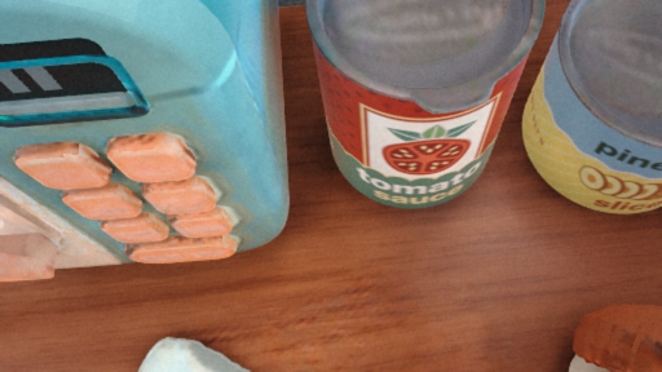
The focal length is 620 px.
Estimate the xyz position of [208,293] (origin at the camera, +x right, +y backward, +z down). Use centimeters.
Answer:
(-4.4, -22.6, 3.9)

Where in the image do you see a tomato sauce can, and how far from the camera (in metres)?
(369, 138), 0.186 metres

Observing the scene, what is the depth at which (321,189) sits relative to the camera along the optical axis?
238 millimetres

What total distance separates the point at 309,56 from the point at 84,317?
5.27 inches

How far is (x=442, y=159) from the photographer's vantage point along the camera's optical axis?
0.191 m

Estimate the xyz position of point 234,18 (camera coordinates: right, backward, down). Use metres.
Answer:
(-0.020, -0.128, -0.034)

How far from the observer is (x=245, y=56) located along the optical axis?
138 millimetres

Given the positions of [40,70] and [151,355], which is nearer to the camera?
[40,70]

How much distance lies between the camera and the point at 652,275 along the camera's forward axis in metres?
0.216

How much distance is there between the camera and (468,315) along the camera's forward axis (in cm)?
21.6

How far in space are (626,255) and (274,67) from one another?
13.8 cm

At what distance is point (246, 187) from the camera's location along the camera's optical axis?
0.542 feet

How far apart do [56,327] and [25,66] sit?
5.78 inches

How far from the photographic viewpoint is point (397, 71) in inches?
6.55

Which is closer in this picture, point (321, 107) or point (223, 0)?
point (223, 0)

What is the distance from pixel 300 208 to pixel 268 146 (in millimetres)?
75

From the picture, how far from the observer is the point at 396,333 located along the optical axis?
0.216m
